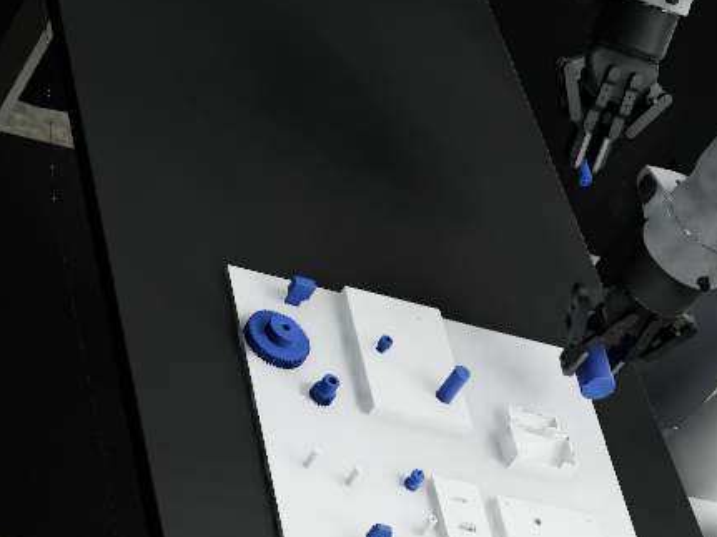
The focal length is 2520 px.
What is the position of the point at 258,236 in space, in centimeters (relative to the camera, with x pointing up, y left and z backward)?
(2.9, 9.3, -235.3)

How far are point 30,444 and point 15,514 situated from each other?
0.400 ft

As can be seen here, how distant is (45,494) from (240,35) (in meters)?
0.750

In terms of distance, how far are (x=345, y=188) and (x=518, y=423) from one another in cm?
31.5

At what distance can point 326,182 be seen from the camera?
8.102 feet

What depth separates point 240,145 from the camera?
2441mm

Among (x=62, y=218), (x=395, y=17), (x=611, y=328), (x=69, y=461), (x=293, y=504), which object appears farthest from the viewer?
(x=62, y=218)

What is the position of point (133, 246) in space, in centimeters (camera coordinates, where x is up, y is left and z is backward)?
(1.9, 20.0, -225.2)

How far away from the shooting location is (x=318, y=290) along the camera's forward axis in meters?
2.330

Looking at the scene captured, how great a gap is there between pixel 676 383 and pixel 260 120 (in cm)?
64.7

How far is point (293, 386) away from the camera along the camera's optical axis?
221.5 centimetres

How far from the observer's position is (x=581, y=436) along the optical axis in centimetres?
237.2

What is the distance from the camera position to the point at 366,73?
2.644 metres

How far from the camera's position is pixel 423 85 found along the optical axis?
268.3 cm

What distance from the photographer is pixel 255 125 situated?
2477mm

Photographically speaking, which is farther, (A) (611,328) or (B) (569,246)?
(B) (569,246)

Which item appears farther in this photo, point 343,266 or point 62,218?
point 62,218

